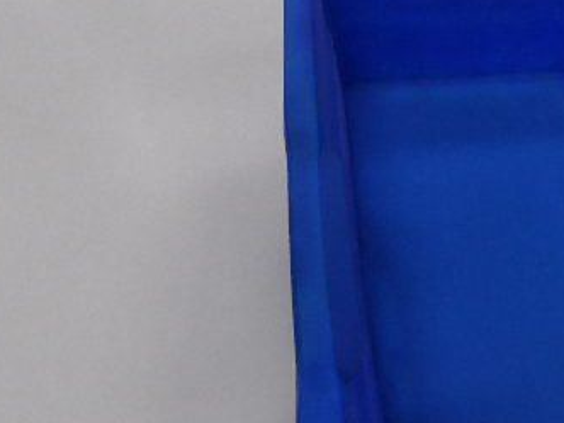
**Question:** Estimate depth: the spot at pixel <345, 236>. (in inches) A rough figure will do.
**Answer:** 4in

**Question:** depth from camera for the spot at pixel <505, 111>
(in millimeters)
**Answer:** 191mm

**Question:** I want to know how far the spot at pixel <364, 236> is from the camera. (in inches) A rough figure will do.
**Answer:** 7in

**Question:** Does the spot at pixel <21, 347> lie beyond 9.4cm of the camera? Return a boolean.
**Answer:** true

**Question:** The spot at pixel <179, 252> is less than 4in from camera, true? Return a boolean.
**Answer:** false

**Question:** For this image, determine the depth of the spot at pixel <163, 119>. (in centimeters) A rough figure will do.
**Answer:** 24cm

